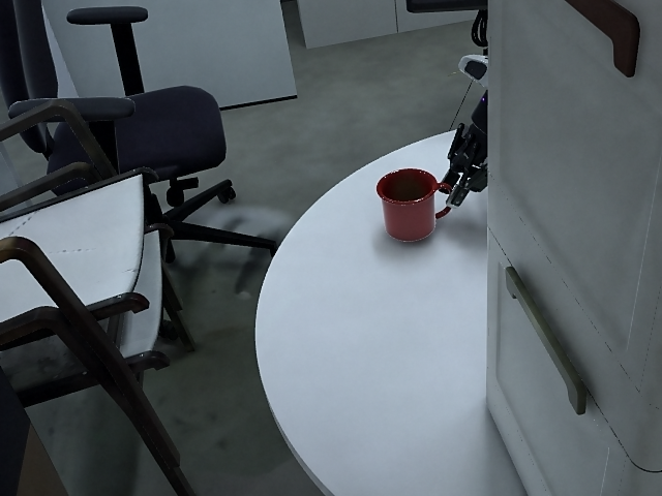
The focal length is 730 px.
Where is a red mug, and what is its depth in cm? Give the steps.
Pixel: (410, 209)
Edges: (409, 168), (424, 237)
Size in the image = sqrt((424 - 409)**2 + (237 - 168)**2) = 71 px
True size ~ 11.0 cm
Distance = focal length * true size / size in the image = 730 * 11.0 / 71 = 113.1 cm
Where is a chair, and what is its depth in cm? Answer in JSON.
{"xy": [97, 229], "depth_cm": 158.3}
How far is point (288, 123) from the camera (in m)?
2.990
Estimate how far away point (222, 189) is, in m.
2.508
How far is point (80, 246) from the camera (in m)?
1.561
